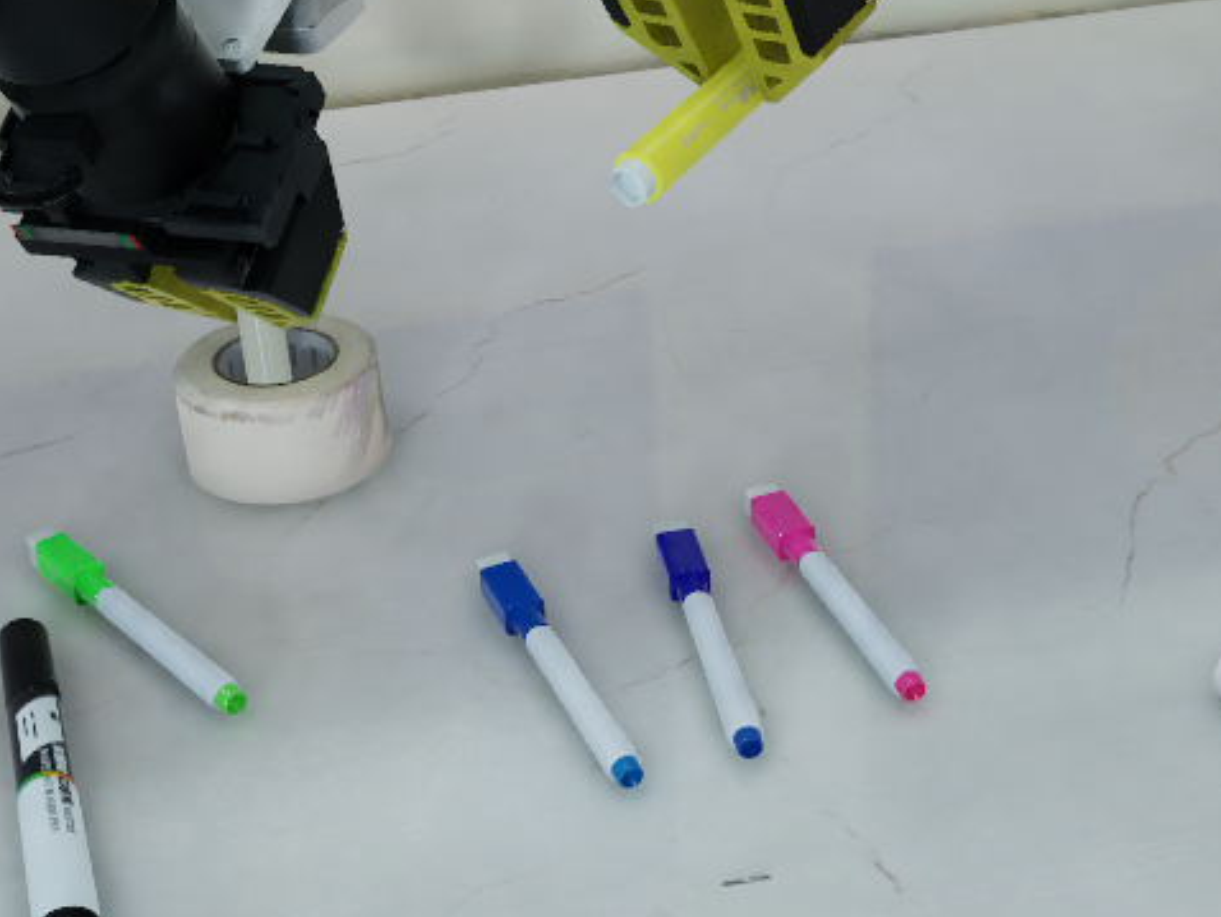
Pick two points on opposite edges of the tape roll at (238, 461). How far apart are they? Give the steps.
Real size ≈ 6.8 cm
Opposite edges: (181, 421), (385, 399)
Apparent size = √((385 - 181)² + (421 - 399)²) = 205 px
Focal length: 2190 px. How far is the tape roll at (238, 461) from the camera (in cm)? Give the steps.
Distance = focal length · real size / apparent size = 2190 · 6.8 / 205 = 72.6 cm
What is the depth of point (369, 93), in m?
1.06
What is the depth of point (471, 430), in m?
0.78
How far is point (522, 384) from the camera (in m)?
0.81
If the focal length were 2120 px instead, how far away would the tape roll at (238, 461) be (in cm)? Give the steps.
Distance = focal length · real size / apparent size = 2120 · 6.8 / 205 = 70.3 cm
